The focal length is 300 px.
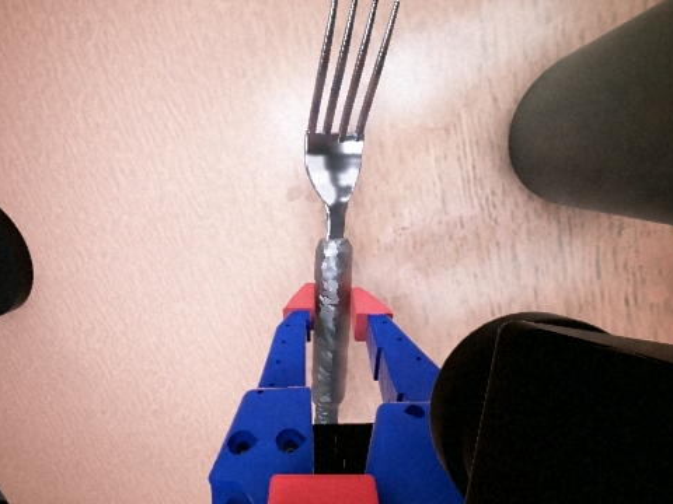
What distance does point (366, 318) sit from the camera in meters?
0.122

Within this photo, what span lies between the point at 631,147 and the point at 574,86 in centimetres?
3.7

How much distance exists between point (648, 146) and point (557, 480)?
0.341 feet

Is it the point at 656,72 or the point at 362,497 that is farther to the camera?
the point at 656,72

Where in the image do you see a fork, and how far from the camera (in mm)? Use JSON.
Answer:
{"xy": [340, 156], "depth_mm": 129}

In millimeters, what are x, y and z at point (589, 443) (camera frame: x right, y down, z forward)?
(13, 10, 16)

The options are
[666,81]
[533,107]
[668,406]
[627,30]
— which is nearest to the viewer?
[668,406]

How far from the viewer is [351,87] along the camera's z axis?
113mm

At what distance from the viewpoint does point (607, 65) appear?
0.099 meters

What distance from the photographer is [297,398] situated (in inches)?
2.86

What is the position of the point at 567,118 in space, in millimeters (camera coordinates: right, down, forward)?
(80, -47, 113)

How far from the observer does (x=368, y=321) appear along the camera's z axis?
120 millimetres

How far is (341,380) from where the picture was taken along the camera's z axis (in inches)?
6.01

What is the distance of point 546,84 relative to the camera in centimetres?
13.4

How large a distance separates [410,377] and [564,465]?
8.1cm

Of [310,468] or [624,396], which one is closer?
[624,396]

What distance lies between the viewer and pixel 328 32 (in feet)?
0.316

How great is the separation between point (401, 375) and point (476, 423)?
0.263ft
